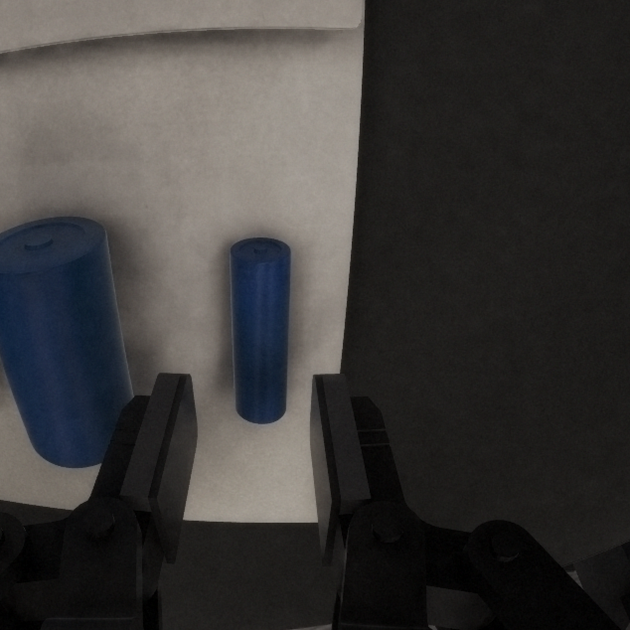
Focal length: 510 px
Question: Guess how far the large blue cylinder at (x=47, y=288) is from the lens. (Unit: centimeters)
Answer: 9.8 centimeters.

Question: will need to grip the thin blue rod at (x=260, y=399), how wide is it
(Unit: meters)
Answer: 0.014 meters.

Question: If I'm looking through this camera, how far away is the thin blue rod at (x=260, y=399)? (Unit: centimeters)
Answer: 13.3 centimeters.

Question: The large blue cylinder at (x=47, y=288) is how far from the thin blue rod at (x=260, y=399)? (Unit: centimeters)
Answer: 6.3 centimeters.

